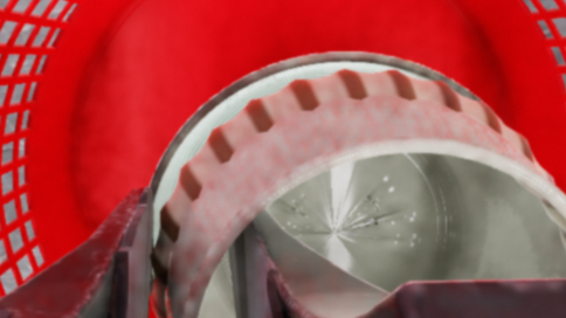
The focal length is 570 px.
Quick one: depth of the red trash bin seen at (184, 34), in cm? Just the number.
20.9

Does pixel (466, 66) appear closer to the camera than pixel (36, 112) in this picture?
no

Camera distance of pixel (207, 23), in cm? Just the number.
20.9

How far from the camera would you say pixel (63, 193) is, in cm? Just the number.
21.1

Say the depth of pixel (240, 40). In cm, please. Just the number.
21.1

